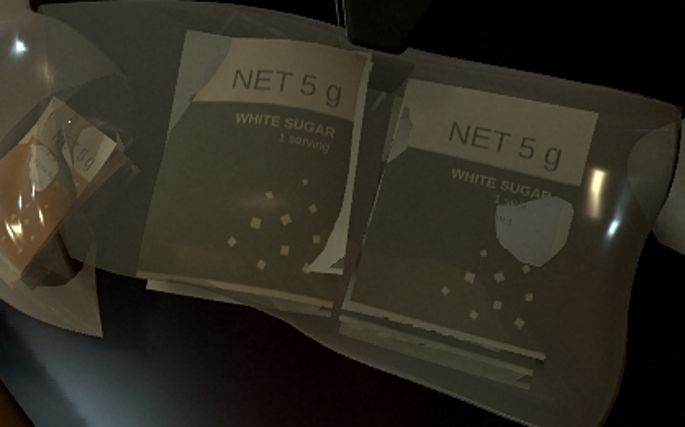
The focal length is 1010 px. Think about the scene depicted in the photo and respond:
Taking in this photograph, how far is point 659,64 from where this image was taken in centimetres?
123.7

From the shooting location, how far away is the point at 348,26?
0.843ft

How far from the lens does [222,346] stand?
371mm

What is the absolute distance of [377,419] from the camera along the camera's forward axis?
343mm

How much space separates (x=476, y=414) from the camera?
0.335 meters

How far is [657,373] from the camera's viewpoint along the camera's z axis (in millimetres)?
324
